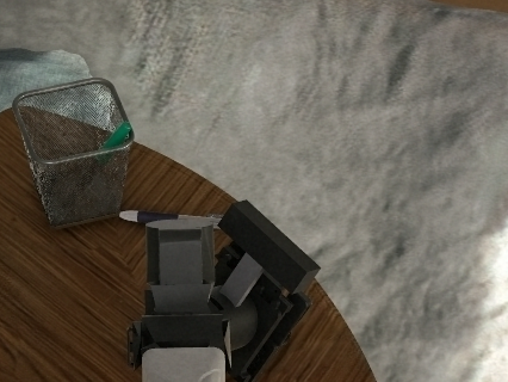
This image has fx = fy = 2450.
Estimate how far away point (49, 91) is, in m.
2.306
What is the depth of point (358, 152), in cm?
308.8
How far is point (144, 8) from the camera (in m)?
3.275
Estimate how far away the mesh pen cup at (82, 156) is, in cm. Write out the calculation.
True span ≈ 13.8 cm
Edge pixels: (62, 83), (101, 219)
Apparent span = √((101 − 62)² + (219 − 83)²) = 141 px
Depth = focal length × true span ÷ apparent span = 2450 × 13.8 ÷ 141 = 239.8 cm
